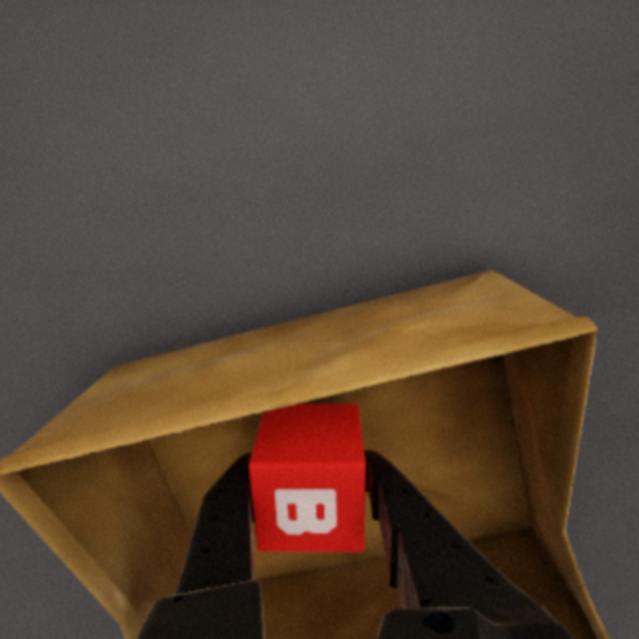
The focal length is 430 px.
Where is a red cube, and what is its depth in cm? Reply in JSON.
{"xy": [318, 480], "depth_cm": 10.8}
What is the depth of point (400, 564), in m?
0.095
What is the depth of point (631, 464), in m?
0.150
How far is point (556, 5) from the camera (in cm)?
10.9
